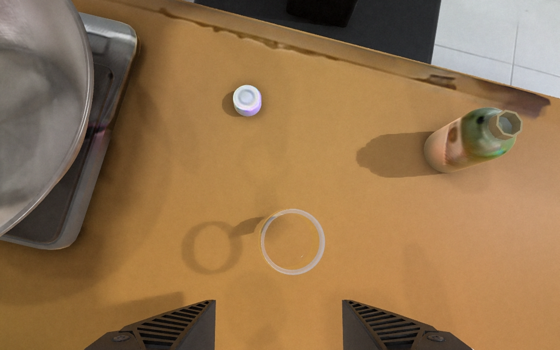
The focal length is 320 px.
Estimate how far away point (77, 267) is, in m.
0.244
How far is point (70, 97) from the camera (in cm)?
24.2
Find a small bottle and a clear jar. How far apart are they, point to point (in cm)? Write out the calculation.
Small bottle: at (495, 130), depth ≈ 20.7 cm
Clear jar: at (294, 249), depth ≈ 25.5 cm
Gap across the image ≈ 15.3 cm
Depth gap = 25.5 - 20.7 = 4.8 cm
Straight-line distance = √(gap across the image² + depth gap²) = √(15.3² + 4.8²) = 16.0 cm
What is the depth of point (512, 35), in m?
1.149
